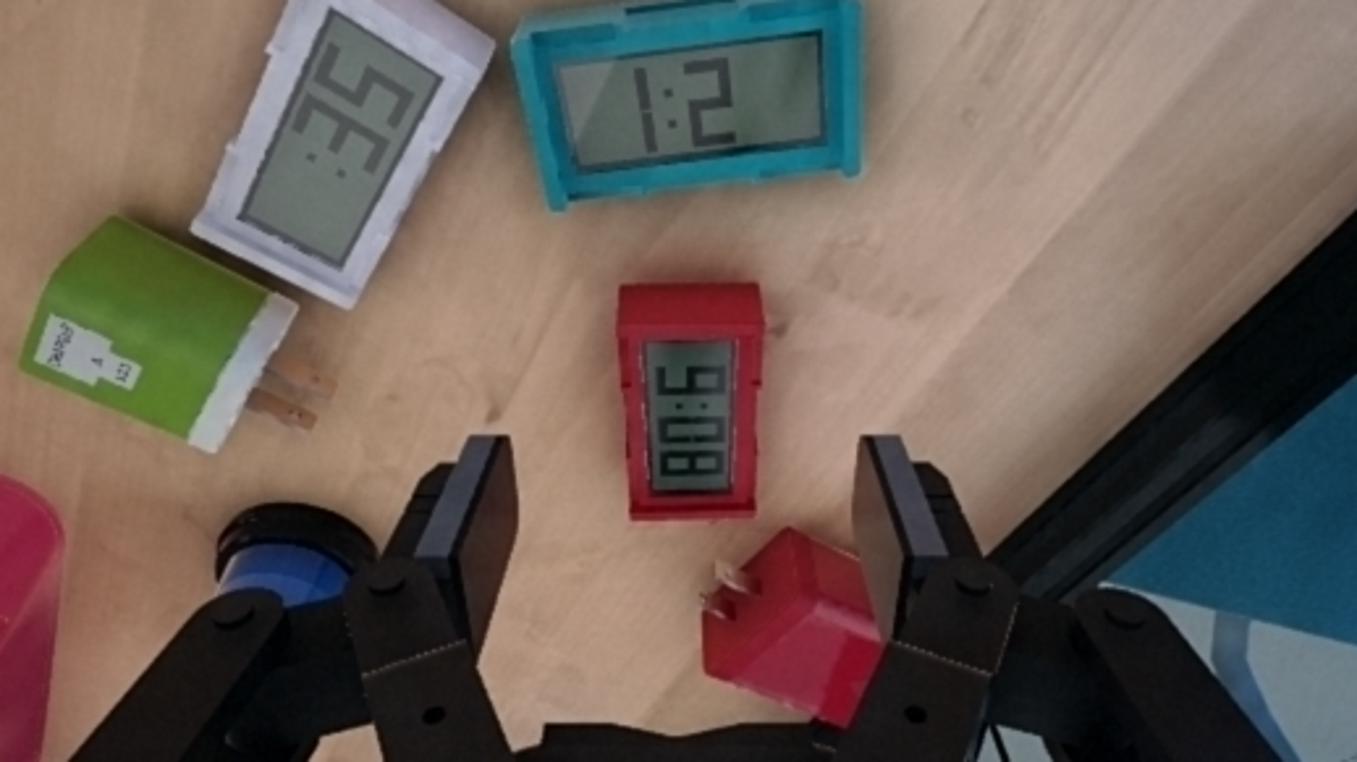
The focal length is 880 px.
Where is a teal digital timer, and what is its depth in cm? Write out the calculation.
Position in the image: (685, 61)
Opposite edges: (526, 115), (861, 74)
Size in the image = sqrt((861 - 526)^2 + (115 - 74)^2) = 337 px
True size: about 6.2 cm
Depth = focal length * true size / size in the image = 880 * 6.2 / 337 = 16.2 cm
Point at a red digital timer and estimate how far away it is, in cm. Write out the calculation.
Position in the image: (671, 433)
Opposite edges: (624, 401), (756, 401)
Size in the image = 756 - 624 = 132 px
True size: about 3.2 cm
Depth = focal length * true size / size in the image = 880 * 3.2 / 132 = 21.3 cm
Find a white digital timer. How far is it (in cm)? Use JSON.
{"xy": [386, 45], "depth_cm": 15.9}
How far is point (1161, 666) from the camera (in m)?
0.108
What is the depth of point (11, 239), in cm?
19.7
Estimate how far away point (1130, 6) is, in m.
0.173
